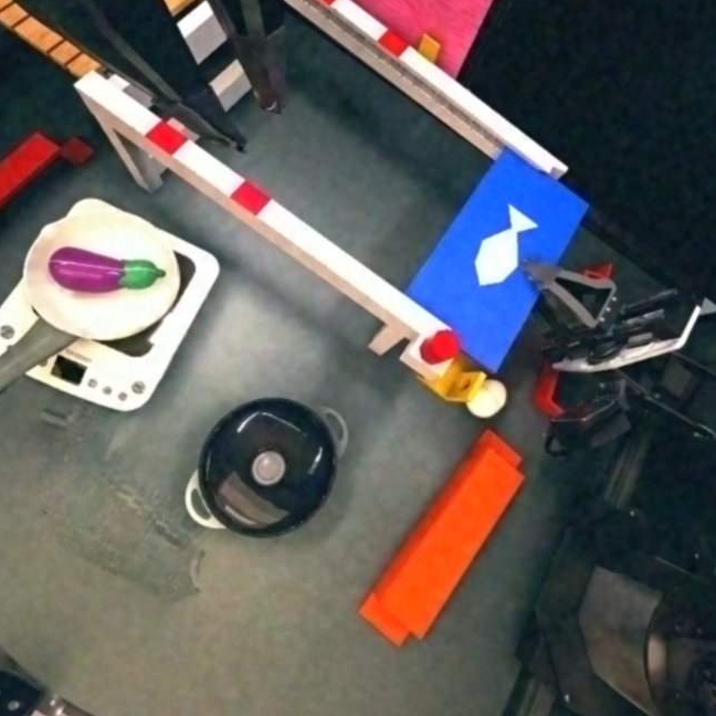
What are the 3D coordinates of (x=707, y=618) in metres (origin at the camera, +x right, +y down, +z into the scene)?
(0.303, 0.225, 0.326)

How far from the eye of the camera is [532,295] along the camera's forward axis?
0.34 metres

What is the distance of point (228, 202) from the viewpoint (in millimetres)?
317

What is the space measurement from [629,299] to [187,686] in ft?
2.19

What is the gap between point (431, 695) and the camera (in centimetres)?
39.1

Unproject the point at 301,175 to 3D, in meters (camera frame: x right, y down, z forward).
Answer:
(-0.068, -0.223, 0.460)

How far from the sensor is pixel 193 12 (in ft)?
1.12

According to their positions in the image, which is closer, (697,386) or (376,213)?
(697,386)

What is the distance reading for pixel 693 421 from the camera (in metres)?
0.34

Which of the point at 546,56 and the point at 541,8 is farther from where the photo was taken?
the point at 546,56

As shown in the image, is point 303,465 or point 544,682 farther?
point 544,682

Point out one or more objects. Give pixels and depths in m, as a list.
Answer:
- table (404, 317): 0.313 m
- toy eggplant (73, 276): 0.333 m
- dark pot lid (248, 449): 0.333 m
- rectangular panel (497, 239): 0.348 m

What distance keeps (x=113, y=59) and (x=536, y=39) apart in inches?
17.36

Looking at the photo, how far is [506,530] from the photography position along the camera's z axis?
431mm

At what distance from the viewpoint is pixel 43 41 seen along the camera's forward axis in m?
0.31

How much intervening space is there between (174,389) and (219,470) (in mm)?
116

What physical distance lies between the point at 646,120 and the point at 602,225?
136 millimetres

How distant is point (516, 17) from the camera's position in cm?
38.0
